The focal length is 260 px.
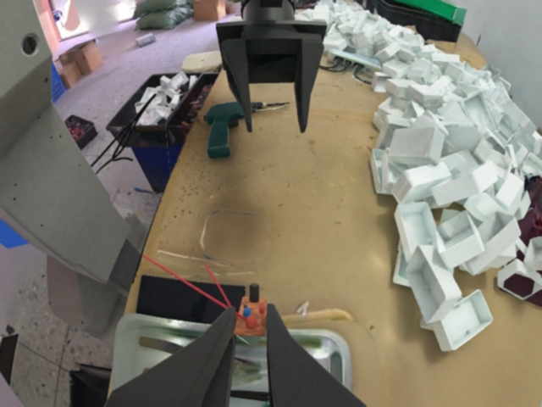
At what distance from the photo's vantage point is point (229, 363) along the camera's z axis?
0.312 feet

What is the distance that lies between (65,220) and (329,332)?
1.562ft

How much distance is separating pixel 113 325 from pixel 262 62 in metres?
0.923

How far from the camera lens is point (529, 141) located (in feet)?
1.382

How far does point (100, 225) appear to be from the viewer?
48.0cm

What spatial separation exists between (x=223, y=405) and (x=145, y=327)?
0.893ft

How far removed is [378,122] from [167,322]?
0.552 metres

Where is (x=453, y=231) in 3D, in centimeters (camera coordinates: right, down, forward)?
(26.2, 4.1, 30.7)

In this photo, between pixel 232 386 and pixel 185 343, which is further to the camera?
pixel 185 343

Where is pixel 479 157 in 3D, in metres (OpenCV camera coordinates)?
(0.359, -0.079, 0.341)

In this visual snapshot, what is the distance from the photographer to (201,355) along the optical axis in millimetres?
67

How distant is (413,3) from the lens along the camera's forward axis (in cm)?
89.7

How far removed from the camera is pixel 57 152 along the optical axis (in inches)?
13.09

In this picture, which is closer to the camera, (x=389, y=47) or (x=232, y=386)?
(x=232, y=386)

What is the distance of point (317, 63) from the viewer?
19.3 cm

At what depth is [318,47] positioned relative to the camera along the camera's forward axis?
191 mm

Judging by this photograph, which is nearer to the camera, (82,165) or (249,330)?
(249,330)
